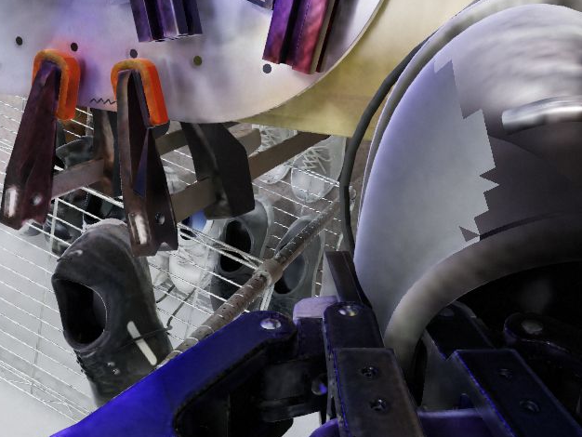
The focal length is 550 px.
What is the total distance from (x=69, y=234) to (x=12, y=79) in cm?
98.4

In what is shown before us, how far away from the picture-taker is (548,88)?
0.330 ft

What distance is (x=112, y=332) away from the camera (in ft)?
2.23

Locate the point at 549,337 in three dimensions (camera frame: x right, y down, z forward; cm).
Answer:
(5.5, 2.5, 11.7)

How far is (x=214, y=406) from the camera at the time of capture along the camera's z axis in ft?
0.32

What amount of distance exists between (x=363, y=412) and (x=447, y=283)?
33 mm

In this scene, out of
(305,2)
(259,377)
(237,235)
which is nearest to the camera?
(259,377)

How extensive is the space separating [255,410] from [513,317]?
0.203ft

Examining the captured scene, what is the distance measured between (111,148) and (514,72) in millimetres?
336

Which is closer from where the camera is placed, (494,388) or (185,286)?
(494,388)

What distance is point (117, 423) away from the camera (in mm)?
86

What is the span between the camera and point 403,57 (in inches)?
10.50

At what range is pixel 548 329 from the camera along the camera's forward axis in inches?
4.73

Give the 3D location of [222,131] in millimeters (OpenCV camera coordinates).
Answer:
(-47, -60, 378)

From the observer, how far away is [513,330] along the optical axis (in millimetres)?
120

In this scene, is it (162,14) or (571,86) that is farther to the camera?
(162,14)

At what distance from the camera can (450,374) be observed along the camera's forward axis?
10.6 centimetres
